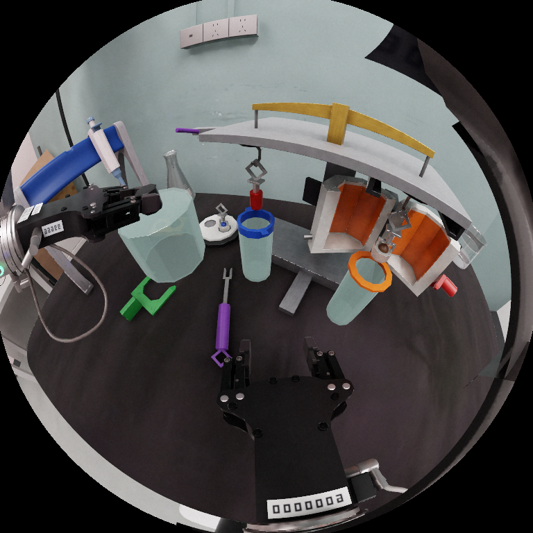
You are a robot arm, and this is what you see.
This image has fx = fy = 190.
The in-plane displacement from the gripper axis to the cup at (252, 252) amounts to 2.4 centimetres left and 6.9 centimetres up.
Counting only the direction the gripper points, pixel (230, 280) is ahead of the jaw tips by 14.8 centimetres.
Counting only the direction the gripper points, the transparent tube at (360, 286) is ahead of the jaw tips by 1.8 centimetres.
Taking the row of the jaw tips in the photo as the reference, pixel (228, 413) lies below it.
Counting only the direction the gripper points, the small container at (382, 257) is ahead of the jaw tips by 1.0 centimetres.
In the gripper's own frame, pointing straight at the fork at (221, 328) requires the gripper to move down.
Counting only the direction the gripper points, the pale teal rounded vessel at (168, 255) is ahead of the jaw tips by 3.8 centimetres.
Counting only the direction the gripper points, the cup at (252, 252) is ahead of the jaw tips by 10.4 centimetres.
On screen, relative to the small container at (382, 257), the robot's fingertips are lower.
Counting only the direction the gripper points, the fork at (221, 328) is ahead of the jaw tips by 6.6 centimetres.
